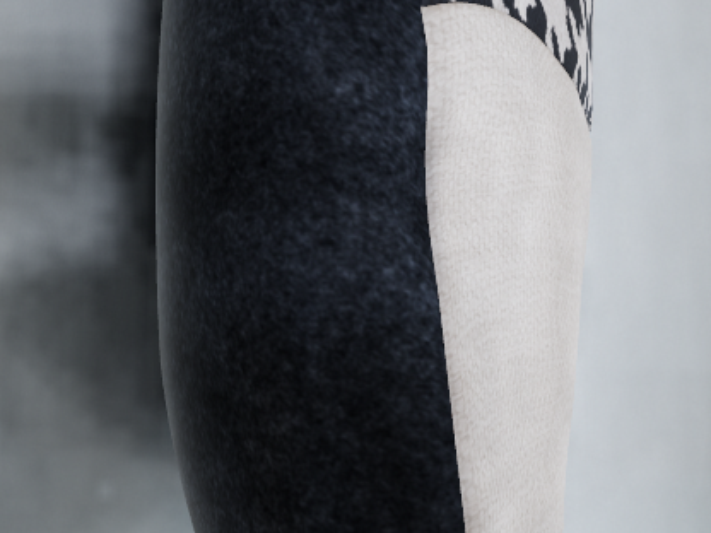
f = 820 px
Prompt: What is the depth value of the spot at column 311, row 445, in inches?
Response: 5.2 inches from the camera.

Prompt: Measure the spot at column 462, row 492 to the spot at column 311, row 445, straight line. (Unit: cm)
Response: Somewhere around 2.6 centimeters.

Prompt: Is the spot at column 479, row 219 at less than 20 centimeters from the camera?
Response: yes

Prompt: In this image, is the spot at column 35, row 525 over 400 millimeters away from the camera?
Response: no

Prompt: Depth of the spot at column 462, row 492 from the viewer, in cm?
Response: Around 13.3 centimeters.

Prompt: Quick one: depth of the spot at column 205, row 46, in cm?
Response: 14.8 centimeters or so.

